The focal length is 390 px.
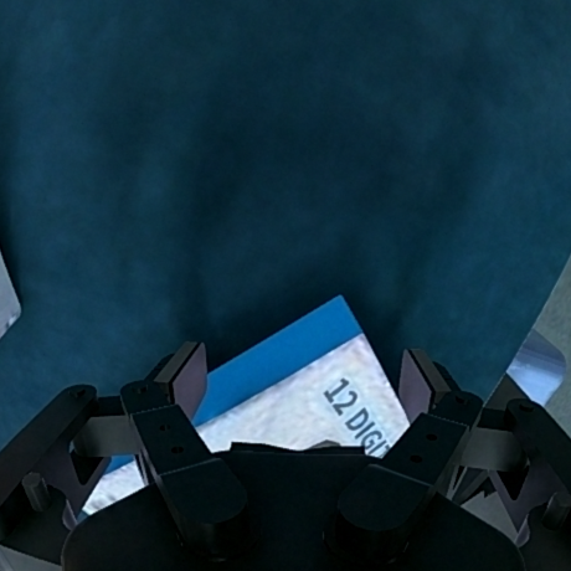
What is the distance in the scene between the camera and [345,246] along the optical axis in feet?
0.492

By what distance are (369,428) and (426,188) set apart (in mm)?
96

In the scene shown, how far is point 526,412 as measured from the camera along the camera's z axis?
3.52 inches

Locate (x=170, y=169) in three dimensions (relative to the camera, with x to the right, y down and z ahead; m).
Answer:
(-0.042, -0.042, 0.134)

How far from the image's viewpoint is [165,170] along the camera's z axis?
0.439 feet

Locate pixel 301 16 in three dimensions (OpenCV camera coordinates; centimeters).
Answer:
(0.4, -9.5, 11.6)

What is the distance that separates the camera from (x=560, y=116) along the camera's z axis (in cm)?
13.3

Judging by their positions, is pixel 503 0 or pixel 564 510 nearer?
pixel 564 510

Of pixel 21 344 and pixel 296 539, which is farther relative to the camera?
pixel 21 344

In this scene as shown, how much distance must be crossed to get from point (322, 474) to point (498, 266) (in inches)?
5.17

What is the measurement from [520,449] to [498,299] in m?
0.092

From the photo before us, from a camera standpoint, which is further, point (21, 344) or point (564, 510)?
point (21, 344)

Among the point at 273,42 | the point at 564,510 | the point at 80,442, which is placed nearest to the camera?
the point at 564,510

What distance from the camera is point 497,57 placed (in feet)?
0.405

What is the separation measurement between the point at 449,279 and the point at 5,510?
17.0 centimetres

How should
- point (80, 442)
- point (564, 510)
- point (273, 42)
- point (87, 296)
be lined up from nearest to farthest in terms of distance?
point (564, 510)
point (80, 442)
point (273, 42)
point (87, 296)

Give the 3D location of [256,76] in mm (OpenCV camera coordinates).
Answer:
(-11, -73, 124)

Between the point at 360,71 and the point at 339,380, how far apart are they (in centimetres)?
11.0

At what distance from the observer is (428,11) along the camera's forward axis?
11.6 cm

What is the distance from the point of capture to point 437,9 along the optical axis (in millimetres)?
116

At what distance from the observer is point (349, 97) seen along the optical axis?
129mm

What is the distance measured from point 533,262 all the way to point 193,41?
172 mm

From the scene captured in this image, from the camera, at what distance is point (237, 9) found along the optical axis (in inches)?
4.47
